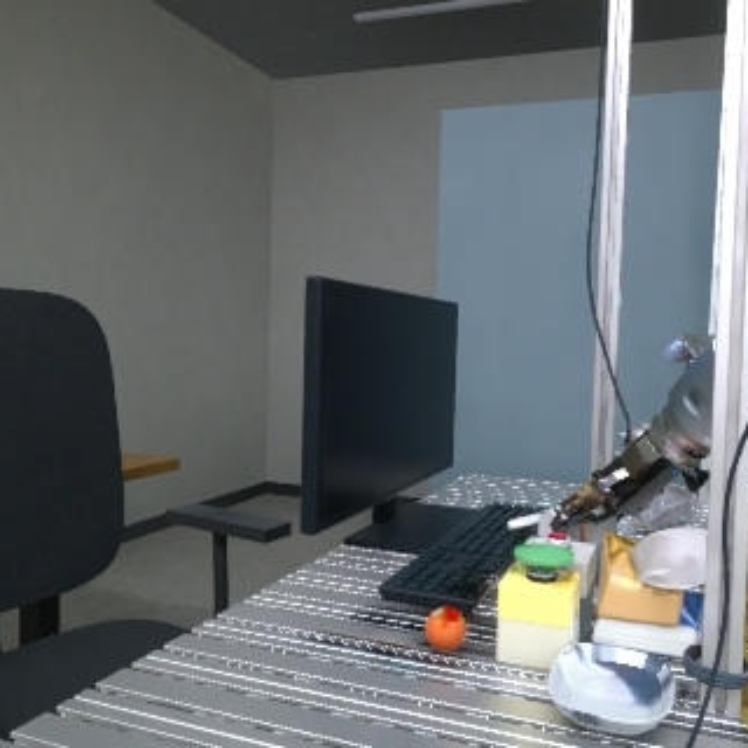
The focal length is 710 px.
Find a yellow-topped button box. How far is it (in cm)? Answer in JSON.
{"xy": [536, 643], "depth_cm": 65.0}
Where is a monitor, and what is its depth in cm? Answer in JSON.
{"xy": [405, 424], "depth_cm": 113.2}
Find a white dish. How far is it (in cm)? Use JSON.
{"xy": [606, 700], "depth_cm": 58.5}
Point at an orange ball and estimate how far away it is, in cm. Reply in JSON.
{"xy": [440, 632], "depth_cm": 66.4}
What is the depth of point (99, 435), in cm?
138.9
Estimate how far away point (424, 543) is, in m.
1.006
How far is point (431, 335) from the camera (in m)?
1.226
